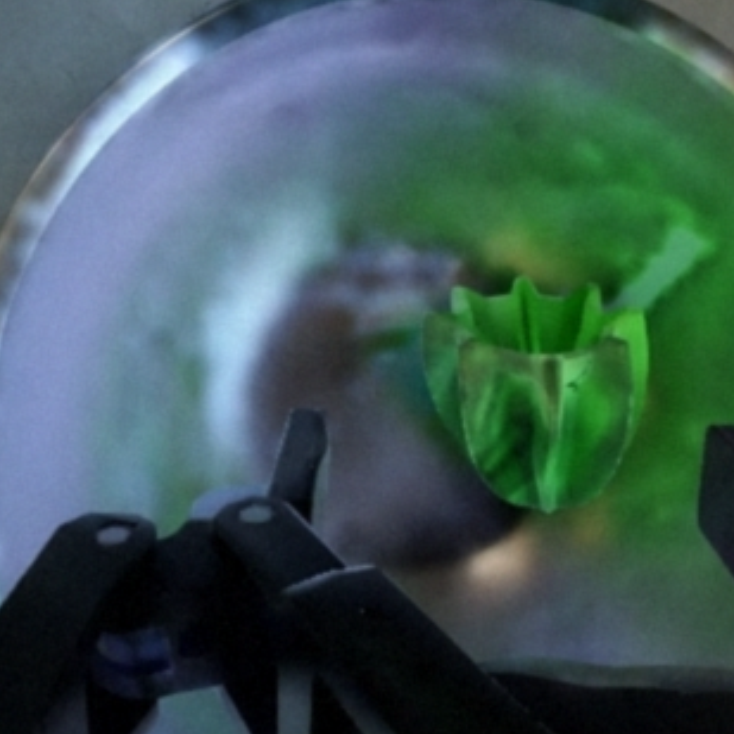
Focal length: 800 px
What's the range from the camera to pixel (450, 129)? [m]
about 0.205 metres

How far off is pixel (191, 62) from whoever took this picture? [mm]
about 143 millimetres

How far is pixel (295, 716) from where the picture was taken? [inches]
about 3.8 inches

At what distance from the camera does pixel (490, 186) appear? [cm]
about 22.0 centimetres

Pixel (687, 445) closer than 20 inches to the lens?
yes

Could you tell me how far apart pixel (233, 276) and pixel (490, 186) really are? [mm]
about 76 millimetres

